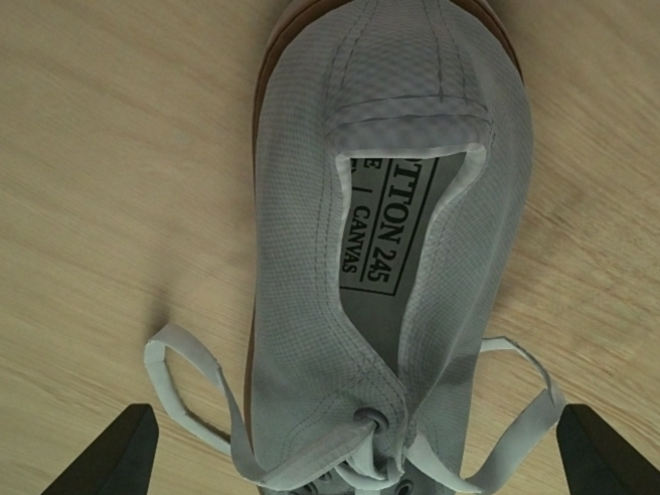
How far are the spot at <112, 382> and the spot at <612, 175> from each other? Use mm. 210
Checking: how far is the spot at <251, 67> from my camera right now? Use mm. 139
depth of the spot at <112, 382>
Use mm. 221
Which object, the spot at <15, 226> or the spot at <52, 47>, has more distance to the camera? spot at <15, 226>
How far is the spot at <612, 175> from where the picture was taken? Use mm. 154
